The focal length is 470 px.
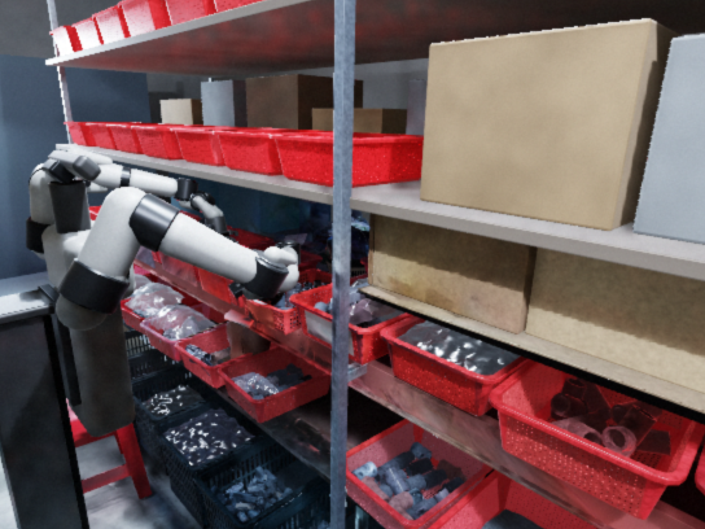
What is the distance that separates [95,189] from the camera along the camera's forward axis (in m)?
1.237

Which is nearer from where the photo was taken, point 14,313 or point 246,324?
point 14,313

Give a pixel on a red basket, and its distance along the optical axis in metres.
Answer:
(262,406), 1.497 metres

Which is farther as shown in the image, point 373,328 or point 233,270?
point 373,328

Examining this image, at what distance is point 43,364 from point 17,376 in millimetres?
42

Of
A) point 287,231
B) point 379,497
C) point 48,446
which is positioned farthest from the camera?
point 287,231

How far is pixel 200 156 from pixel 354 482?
1.061 meters

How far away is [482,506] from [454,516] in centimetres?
12.0

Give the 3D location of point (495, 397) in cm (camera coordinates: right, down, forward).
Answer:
(24.1, 22.3, 79.6)

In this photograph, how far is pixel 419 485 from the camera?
49.50 inches

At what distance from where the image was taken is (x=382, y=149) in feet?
3.525

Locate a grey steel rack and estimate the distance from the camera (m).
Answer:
(345, 25), 0.857 m

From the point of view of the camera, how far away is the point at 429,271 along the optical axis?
36.72 inches

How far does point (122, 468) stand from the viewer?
1.912 metres

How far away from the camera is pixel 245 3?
1166mm

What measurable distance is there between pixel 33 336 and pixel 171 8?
1.082 m

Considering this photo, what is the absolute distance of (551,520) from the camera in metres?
1.127

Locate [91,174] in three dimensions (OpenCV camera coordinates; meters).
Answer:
(-0.454, -0.156, 0.814)

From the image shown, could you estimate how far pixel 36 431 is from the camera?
87.8cm
